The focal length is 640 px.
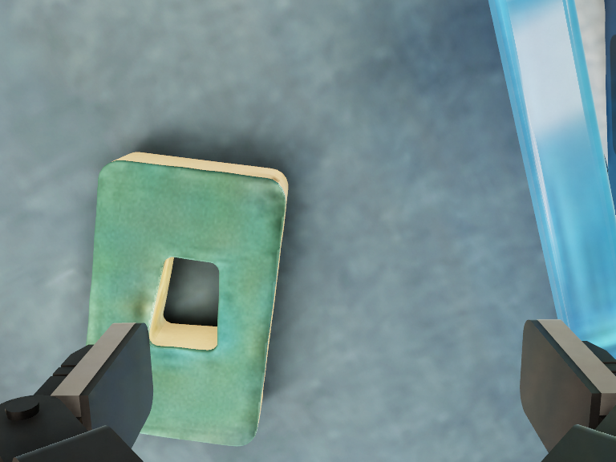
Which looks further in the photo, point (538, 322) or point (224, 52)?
point (224, 52)

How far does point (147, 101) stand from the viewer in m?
0.25

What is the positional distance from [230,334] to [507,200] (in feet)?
0.41

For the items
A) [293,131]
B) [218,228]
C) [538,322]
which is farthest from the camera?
[293,131]

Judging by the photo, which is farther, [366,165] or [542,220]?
[366,165]

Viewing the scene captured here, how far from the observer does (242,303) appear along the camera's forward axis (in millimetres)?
243

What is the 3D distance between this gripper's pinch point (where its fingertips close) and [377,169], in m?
0.12

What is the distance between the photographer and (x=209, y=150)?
0.26 metres

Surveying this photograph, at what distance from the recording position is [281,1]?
9.67 inches

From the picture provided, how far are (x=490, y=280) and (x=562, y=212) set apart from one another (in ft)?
0.39

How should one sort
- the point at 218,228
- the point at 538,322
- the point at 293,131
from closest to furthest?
the point at 538,322, the point at 218,228, the point at 293,131

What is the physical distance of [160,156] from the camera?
9.90 inches

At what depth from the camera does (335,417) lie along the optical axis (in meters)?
0.29

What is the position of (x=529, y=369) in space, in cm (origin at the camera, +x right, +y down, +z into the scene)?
(4.8, 3.0, 14.0)

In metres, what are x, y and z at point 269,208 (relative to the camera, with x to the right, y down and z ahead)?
(-0.014, -0.008, 0.234)

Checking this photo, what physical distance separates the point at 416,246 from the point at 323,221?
1.58 inches

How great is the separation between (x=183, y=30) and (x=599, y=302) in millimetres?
177

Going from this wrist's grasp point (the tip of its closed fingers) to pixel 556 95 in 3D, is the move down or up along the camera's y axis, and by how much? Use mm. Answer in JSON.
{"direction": "up", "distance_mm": 60}

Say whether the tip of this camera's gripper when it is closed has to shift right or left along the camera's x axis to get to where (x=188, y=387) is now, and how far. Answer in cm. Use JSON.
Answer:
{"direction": "left", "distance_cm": 5.3}

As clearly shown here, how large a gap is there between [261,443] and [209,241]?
4.19 inches

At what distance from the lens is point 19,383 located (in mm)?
283

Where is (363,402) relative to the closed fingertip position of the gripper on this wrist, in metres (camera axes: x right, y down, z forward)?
(0.018, 0.047, 0.132)

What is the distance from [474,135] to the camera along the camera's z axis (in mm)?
257

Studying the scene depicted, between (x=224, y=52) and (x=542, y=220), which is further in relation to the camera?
(x=224, y=52)

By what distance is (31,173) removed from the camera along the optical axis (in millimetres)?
261

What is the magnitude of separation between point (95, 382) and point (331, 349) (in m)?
0.17

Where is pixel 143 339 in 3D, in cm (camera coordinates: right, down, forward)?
(-3.7, 2.4, 14.3)
